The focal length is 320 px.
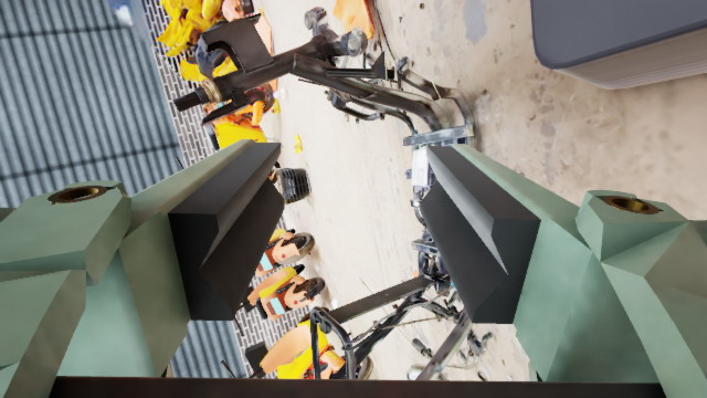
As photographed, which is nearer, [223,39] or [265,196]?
[265,196]

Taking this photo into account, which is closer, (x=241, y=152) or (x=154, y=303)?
(x=154, y=303)

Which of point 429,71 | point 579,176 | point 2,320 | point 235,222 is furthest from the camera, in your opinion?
point 429,71

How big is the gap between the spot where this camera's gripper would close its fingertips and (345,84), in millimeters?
640

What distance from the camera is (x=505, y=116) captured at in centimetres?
67.9

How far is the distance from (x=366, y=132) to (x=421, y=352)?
945 millimetres

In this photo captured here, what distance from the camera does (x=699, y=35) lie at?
9.82 inches

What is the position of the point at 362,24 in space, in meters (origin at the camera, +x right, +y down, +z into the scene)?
(0.031, -0.570, 1.058)

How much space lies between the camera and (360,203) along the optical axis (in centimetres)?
164.7

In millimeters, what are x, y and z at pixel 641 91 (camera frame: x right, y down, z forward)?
(405, -151, 454)

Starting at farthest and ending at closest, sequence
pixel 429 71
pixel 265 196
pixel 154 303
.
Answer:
pixel 429 71 > pixel 265 196 > pixel 154 303

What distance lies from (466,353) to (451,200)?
1.169m

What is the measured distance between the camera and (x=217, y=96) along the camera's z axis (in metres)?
0.579

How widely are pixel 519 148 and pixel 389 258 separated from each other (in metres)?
0.916

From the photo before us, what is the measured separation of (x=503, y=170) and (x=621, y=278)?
43mm

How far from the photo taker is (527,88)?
0.615 meters

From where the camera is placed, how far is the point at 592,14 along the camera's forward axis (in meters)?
0.289

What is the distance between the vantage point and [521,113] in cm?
64.0

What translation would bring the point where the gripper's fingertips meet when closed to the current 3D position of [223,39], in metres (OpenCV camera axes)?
(-0.232, -0.278, 0.474)

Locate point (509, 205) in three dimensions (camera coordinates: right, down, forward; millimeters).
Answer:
(27, 1, 56)

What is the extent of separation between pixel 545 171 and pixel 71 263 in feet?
2.364

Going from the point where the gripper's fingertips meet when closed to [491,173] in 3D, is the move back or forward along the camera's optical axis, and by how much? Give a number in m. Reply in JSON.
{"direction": "back", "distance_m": 0.031}

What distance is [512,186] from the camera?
6.3cm

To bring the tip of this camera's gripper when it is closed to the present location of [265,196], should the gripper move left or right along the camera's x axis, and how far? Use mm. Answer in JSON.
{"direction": "left", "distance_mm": 25}

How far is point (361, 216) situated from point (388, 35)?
2.963 ft

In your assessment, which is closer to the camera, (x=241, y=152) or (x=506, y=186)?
(x=506, y=186)

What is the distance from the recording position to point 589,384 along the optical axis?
0.023 meters
